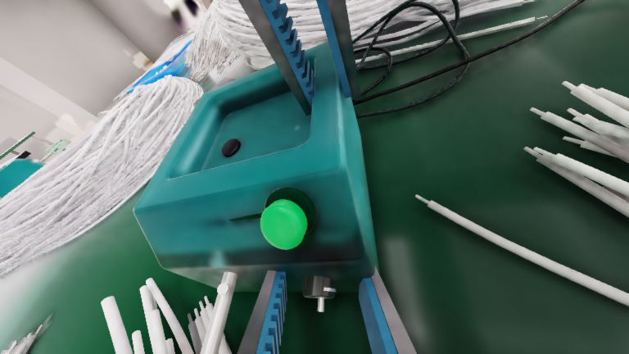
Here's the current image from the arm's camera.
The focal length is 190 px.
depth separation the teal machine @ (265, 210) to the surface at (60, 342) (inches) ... 3.8
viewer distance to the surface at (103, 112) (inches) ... 19.8
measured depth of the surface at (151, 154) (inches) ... 10.3
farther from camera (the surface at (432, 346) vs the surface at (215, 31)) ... surface at (215, 31)
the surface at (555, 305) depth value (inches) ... 2.6
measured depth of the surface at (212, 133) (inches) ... 4.7
